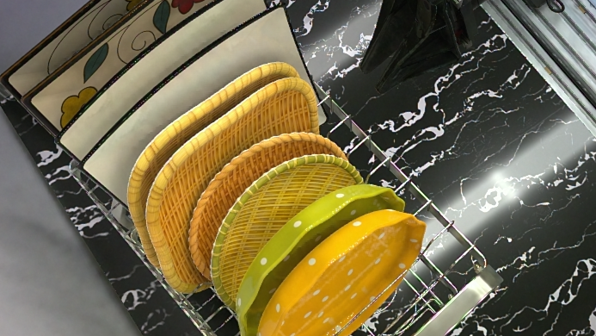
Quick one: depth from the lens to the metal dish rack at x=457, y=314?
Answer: It's 70.2 centimetres away.
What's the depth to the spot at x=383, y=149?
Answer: Roughly 118.5 centimetres.
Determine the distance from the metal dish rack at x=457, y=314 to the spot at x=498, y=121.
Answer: About 54.3 centimetres apart.
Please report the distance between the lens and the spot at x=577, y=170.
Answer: 115.2 centimetres or so.
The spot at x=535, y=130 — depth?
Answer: Estimated at 117.3 centimetres.
